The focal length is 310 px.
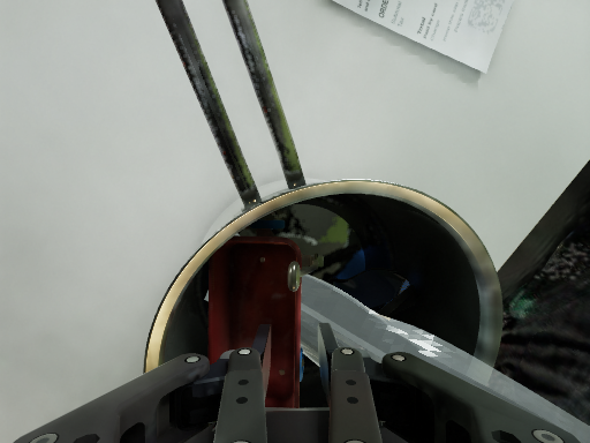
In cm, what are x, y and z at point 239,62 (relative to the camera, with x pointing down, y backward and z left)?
(-10.3, -20.0, 3.6)

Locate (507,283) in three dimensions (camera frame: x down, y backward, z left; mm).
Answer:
(114, -567, -392)

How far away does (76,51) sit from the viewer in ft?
0.596

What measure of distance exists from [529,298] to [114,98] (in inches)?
26.86

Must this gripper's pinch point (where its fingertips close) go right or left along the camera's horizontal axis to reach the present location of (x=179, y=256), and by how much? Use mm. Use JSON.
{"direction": "left", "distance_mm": 84}

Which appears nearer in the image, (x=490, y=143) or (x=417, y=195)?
(x=417, y=195)

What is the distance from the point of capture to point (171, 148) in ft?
0.670

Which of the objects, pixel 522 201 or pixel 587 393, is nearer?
pixel 522 201

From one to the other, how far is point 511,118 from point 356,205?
5.86 inches

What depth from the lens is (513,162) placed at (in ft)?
0.854

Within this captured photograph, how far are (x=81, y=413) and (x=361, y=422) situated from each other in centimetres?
7.3

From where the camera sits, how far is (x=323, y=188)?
0.121 metres

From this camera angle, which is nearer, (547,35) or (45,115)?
(45,115)

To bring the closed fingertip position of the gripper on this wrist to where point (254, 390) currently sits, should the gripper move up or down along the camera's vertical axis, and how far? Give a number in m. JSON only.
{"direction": "up", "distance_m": 0.018}

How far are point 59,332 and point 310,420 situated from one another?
219 millimetres

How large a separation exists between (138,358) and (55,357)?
55mm

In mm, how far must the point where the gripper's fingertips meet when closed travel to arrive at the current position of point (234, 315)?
42

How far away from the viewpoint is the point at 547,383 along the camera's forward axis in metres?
0.507

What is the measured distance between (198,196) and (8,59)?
0.423 ft

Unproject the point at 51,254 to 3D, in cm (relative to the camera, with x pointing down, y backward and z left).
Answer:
(2.2, -20.5, 16.3)

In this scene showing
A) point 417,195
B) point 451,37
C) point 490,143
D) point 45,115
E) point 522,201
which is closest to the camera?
point 417,195

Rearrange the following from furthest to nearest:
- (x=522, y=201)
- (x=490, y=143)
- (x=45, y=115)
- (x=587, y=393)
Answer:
(x=587, y=393), (x=522, y=201), (x=490, y=143), (x=45, y=115)

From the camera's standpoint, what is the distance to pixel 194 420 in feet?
0.355

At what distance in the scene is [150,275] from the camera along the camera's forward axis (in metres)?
0.221

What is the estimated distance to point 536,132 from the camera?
258mm

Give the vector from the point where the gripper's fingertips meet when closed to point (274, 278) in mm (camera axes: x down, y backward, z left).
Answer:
(-32, -15, 12)

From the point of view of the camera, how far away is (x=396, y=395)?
4.27 inches
